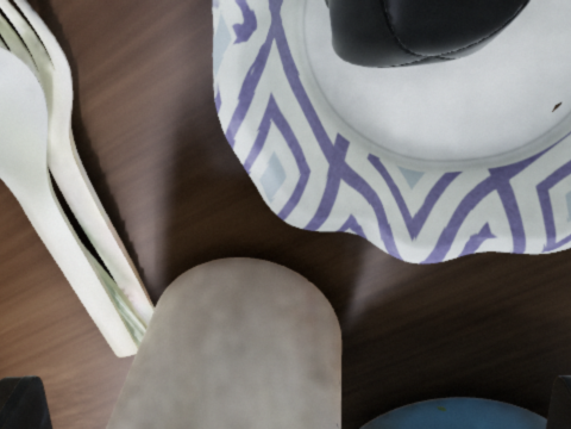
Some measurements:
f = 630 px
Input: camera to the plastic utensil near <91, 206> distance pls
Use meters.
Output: approx. 0.23 m
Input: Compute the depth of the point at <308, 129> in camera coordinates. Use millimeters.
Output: approx. 205 mm
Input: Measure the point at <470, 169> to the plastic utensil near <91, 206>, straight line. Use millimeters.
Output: approx. 138 mm
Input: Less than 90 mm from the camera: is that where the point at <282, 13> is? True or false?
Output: false
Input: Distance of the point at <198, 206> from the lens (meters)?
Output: approx. 0.24 m
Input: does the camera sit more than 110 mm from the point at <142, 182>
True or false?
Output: true
